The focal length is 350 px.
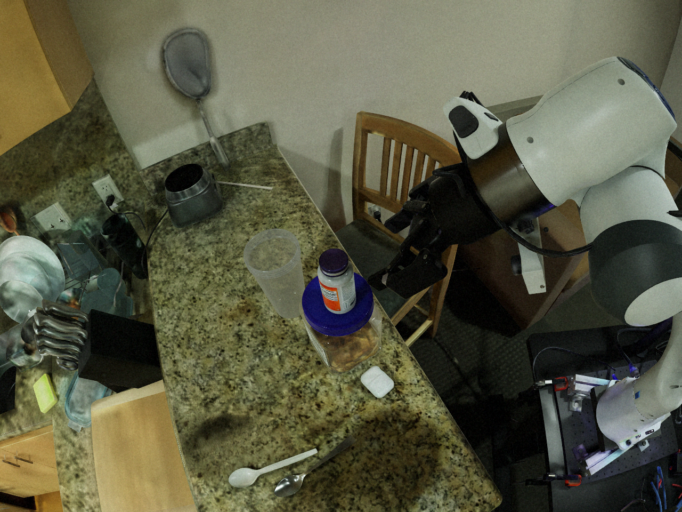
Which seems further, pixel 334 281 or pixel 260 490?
pixel 260 490

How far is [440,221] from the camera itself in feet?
1.04

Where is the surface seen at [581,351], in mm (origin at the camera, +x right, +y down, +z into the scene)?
(690, 273, 827)

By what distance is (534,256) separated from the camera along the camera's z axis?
29.8cm

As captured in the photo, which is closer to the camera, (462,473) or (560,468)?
(462,473)

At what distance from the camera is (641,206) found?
0.20 meters

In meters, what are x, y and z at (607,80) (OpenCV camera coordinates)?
(0.189, -0.124, 0.179)

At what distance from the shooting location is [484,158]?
26.9 cm

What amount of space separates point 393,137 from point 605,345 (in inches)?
37.07

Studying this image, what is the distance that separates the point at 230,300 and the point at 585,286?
2.00m

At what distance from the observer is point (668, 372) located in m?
0.44

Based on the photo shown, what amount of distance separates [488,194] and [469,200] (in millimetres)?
22

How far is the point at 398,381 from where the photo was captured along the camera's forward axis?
62.9 centimetres

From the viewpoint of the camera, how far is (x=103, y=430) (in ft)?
2.19

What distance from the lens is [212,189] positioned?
0.94 m

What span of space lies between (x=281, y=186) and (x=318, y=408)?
0.65 meters

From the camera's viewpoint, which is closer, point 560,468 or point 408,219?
point 408,219
